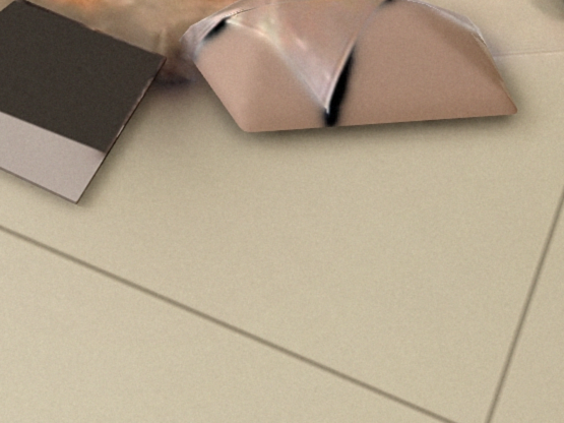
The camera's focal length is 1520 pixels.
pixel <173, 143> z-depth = 82.5 centimetres
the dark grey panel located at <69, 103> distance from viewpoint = 81.9 centimetres
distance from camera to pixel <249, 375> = 77.8 centimetres
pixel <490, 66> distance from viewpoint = 86.3 centimetres
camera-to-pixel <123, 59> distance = 83.6 centimetres
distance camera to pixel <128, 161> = 81.6 centimetres
